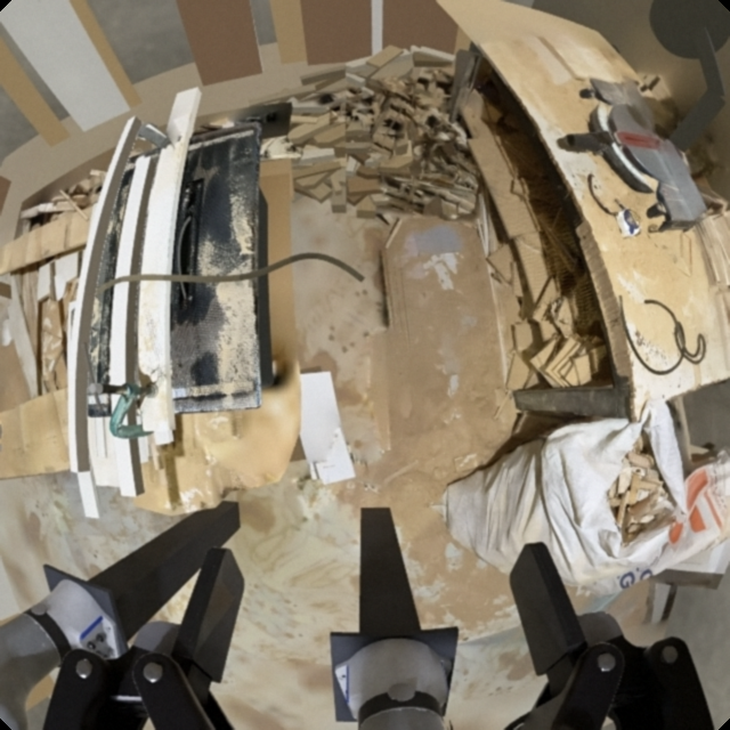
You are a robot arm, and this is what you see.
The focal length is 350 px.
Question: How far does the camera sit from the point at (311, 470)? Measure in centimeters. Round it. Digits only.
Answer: 96

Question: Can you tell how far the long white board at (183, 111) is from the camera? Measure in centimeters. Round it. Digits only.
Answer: 49

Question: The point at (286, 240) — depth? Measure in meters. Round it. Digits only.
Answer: 0.72

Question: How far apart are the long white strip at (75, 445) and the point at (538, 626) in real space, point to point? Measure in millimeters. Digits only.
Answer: 574

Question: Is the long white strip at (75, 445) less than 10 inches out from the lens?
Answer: no

